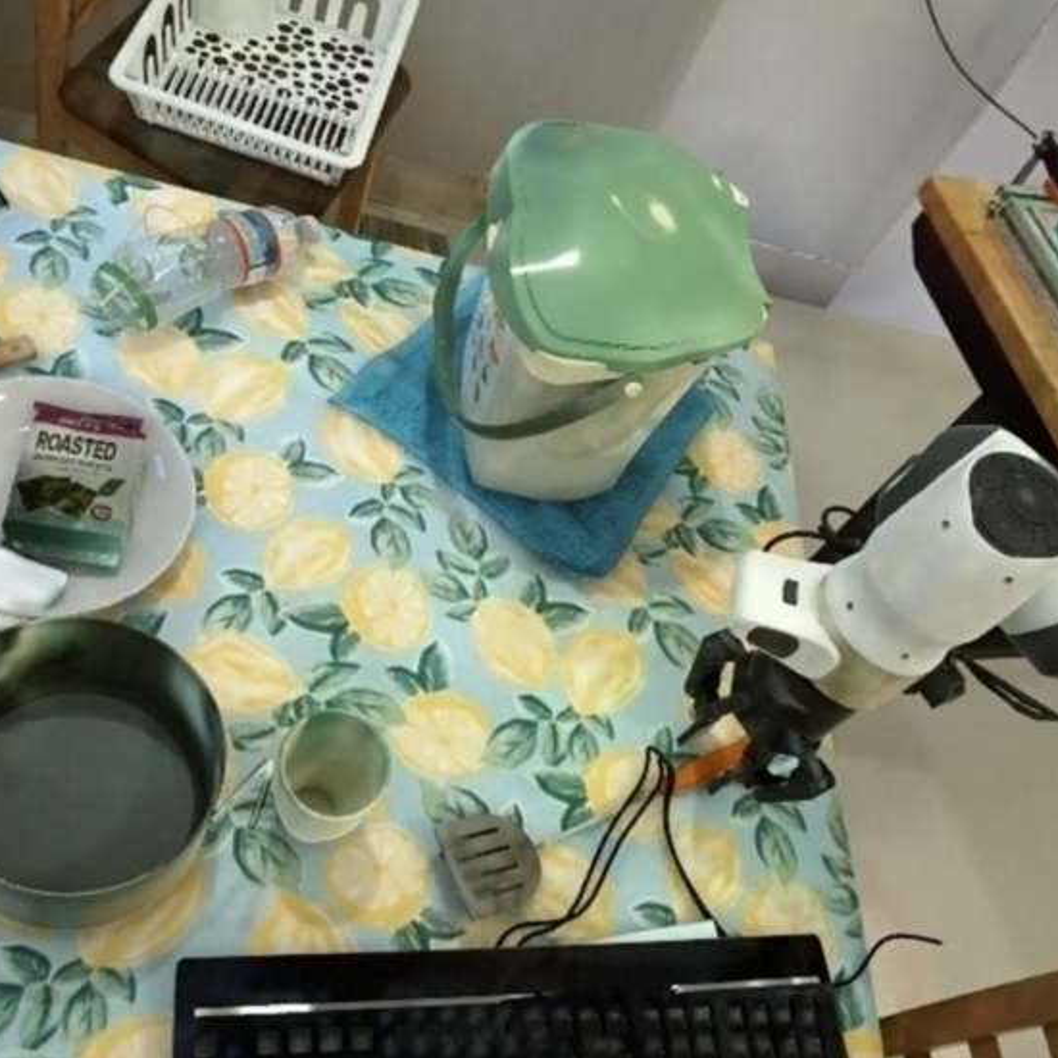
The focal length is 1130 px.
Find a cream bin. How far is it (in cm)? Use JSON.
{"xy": [593, 316], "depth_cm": 82.8}
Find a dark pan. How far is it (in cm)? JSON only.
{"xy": [24, 812], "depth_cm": 74.5}
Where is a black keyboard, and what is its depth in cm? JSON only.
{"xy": [397, 1047], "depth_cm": 69.8}
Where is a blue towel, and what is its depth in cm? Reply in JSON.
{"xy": [587, 529], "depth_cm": 101.2}
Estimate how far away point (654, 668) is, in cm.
95.4
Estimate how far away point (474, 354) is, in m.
1.008
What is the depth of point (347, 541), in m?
0.938
